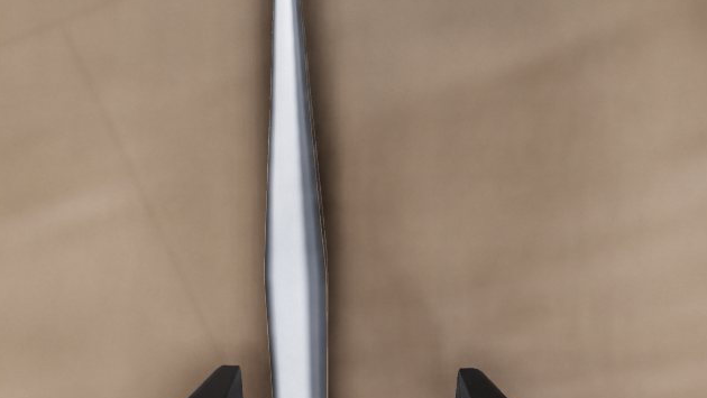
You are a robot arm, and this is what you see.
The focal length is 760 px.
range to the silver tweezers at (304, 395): 11.6cm
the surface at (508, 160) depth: 11.1cm
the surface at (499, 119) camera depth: 10.9cm
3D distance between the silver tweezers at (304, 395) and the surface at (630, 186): 5.7cm
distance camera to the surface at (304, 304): 11.0cm
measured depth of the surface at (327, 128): 10.9cm
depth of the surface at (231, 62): 10.6cm
